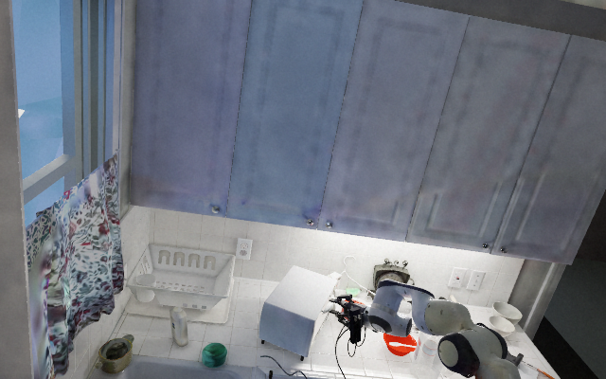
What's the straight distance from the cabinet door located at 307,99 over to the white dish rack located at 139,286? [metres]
1.04 m.
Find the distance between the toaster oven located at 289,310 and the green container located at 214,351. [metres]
0.32 m.
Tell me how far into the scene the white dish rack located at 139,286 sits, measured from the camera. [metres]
1.84 m.
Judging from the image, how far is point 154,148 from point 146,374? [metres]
0.85 m.
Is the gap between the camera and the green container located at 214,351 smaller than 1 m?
No.
